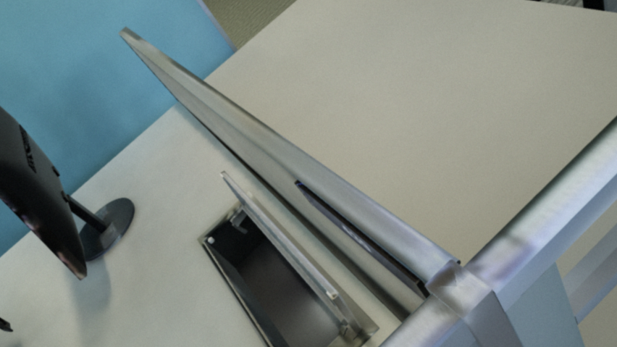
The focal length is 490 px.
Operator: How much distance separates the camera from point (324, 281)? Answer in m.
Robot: 0.720
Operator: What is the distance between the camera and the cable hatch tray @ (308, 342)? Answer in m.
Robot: 0.942
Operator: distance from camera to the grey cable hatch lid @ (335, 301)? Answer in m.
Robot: 0.696
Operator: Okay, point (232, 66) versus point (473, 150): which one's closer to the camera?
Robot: point (473, 150)
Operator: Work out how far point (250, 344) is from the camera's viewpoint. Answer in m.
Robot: 0.839
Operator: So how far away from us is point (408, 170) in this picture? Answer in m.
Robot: 0.922
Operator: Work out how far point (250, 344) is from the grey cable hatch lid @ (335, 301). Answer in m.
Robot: 0.228
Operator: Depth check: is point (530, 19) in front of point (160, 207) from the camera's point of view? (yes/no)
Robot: Yes.
